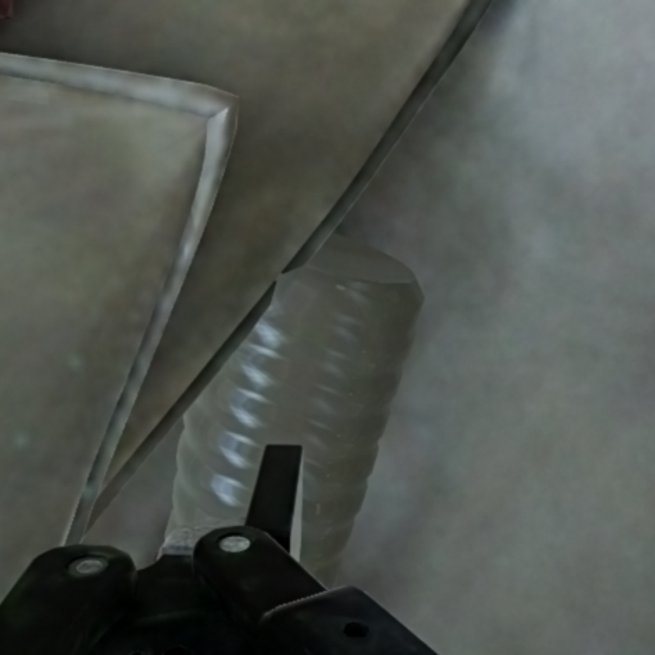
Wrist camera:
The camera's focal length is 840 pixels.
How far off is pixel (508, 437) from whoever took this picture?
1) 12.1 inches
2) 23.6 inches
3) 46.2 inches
1) 12.1 inches
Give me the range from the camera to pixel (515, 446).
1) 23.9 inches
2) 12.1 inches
2) 12.1 inches
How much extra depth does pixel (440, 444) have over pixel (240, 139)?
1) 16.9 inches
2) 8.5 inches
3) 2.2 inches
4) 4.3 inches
4) 4.3 inches
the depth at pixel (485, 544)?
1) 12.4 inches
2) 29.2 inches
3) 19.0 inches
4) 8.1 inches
1) 12.4 inches
